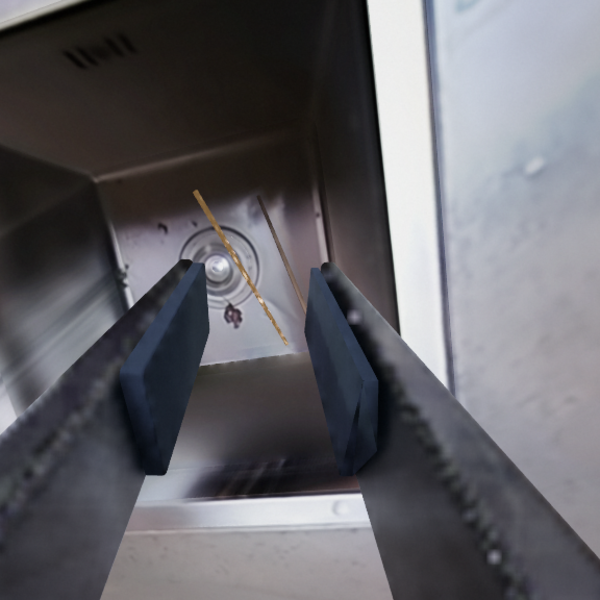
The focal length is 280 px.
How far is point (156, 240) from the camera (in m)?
0.376
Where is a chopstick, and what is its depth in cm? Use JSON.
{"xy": [291, 273], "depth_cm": 35.8}
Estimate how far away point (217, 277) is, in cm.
37.4
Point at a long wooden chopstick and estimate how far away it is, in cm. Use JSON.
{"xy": [276, 327], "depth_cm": 37.2}
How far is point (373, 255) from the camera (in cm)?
18.9
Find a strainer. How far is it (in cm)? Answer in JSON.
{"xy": [219, 278], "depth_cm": 37.4}
